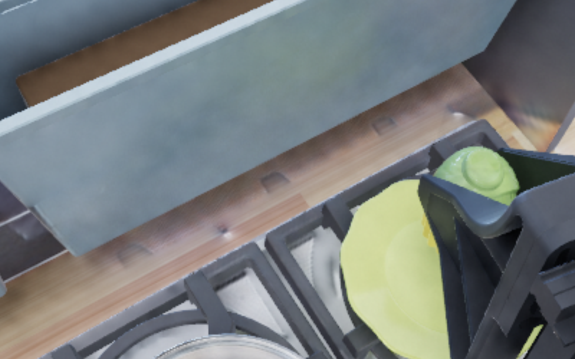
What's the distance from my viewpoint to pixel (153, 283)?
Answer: 14.7 in.
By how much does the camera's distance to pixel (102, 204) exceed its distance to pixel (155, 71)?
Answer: 2.5 in.
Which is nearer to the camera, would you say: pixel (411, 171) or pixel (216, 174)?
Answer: Pixel (216, 174).
